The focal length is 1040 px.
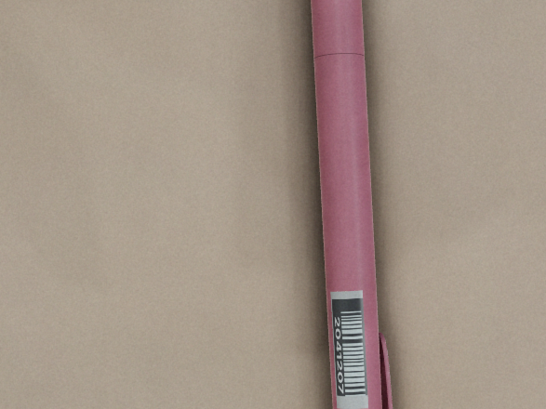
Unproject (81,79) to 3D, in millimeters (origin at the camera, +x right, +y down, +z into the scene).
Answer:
(-39, -25, 214)

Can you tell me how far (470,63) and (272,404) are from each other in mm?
79

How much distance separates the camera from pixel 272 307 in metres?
0.210

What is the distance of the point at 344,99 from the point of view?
19.9 cm

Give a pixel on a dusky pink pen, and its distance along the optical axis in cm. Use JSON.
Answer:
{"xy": [349, 123], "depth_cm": 19.9}

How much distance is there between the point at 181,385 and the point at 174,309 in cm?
1.5

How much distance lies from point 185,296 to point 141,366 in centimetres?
1.6

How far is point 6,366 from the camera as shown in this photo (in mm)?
213

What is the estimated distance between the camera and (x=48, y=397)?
212mm

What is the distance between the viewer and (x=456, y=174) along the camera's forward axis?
208mm

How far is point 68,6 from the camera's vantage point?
215 millimetres

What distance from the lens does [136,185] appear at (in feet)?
0.697

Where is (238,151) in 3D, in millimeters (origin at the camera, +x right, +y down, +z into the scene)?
(-7, -11, 211)

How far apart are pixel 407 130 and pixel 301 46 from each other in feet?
0.090

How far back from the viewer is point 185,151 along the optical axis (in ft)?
0.695
